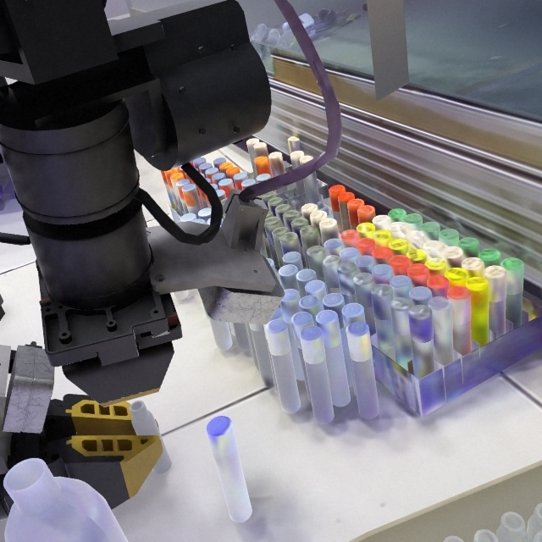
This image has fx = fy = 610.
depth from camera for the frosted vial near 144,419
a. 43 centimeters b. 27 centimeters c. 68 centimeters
a
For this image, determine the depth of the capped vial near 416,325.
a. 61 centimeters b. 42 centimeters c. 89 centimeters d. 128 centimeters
b
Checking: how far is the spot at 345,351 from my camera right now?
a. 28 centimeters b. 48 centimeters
b
